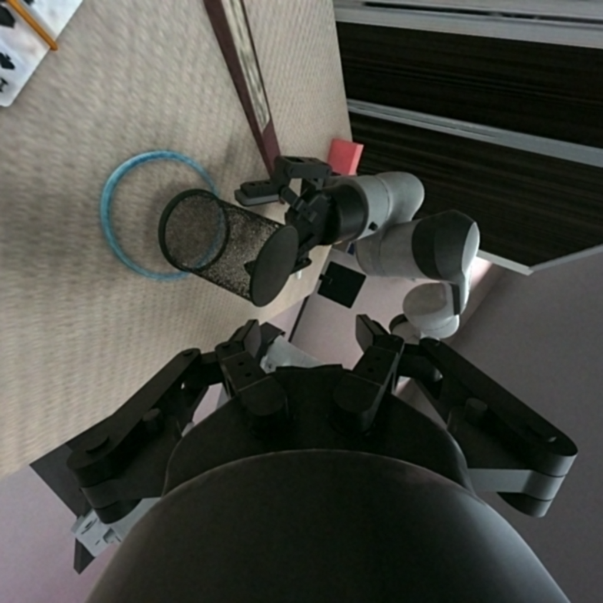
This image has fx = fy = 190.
Depth check: which is nearer the camera, the spot at pixel (351, 386) or the dark red strip at (247, 62)?
[A] the spot at pixel (351, 386)
[B] the dark red strip at (247, 62)
-> [A]
camera to the black mesh pen cup at (270, 285) distance pls
[A] 37 centimetres
[B] 19 centimetres
[C] 73 centimetres
[D] 9 centimetres
-> [B]
Which would the camera see as farther away: the light blue ring at (126, 166) or the spot at pixel (184, 400)?
[A] the spot at pixel (184, 400)
[B] the light blue ring at (126, 166)
-> [B]
